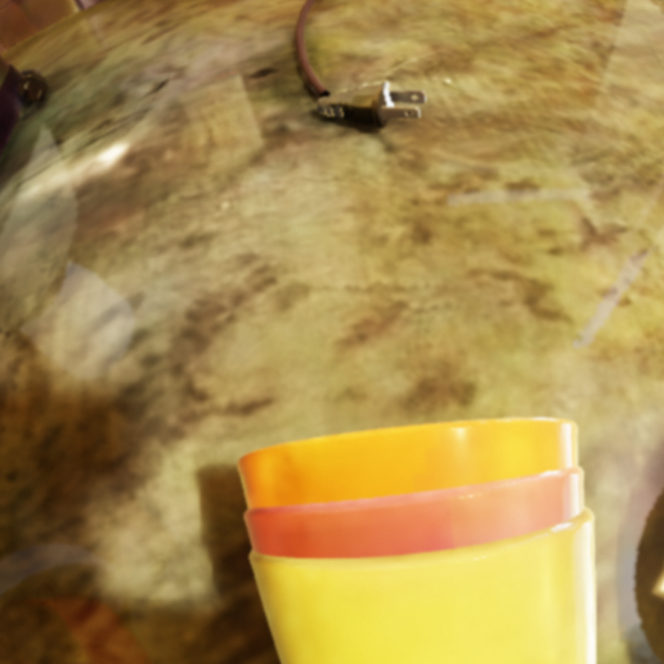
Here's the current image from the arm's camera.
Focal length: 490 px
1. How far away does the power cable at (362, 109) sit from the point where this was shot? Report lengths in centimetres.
~20.2 cm.
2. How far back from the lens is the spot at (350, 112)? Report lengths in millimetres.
~208 mm.
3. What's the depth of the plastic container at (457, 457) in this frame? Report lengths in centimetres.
~6.8 cm.
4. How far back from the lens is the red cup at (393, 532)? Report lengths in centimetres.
~6.6 cm.
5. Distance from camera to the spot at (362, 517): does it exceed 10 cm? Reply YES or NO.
NO.
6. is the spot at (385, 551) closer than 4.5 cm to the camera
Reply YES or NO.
NO.
